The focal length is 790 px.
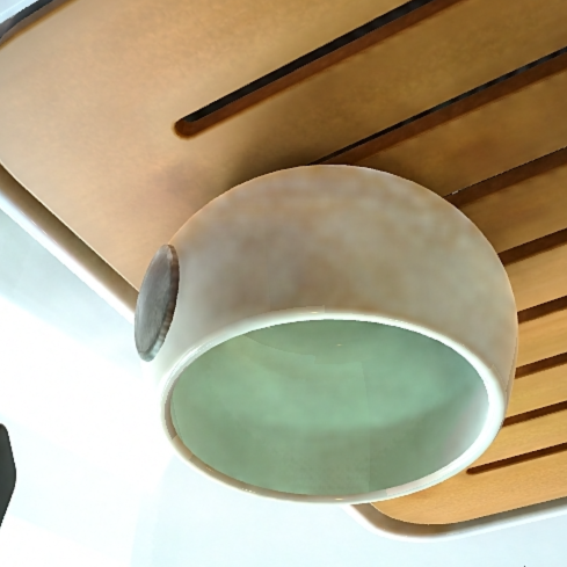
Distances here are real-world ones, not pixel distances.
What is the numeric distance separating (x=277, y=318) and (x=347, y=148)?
6.5cm

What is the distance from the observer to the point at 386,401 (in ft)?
0.540

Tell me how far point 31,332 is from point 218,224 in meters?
0.113

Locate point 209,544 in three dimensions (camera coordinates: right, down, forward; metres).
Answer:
(-0.029, 0.102, 0.311)

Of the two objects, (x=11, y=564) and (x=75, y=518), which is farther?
(x=11, y=564)

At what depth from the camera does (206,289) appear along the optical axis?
117mm

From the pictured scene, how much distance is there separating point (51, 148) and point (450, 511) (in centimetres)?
16.2

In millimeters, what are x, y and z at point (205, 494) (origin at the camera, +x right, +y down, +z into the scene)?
(-27, 75, 281)

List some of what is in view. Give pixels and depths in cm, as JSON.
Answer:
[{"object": "tea cup", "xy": [246, 334], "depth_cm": 16.5}]

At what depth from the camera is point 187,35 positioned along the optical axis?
0.123 meters

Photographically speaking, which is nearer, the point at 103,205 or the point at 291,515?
the point at 103,205

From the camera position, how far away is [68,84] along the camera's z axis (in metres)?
0.130

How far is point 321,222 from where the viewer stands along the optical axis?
0.115m

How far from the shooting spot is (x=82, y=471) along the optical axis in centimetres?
27.1

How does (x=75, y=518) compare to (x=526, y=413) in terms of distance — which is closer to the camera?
(x=526, y=413)

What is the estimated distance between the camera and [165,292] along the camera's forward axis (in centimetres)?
12.3

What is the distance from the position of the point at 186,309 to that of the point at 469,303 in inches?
1.65

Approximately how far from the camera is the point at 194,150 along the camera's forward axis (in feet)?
0.458
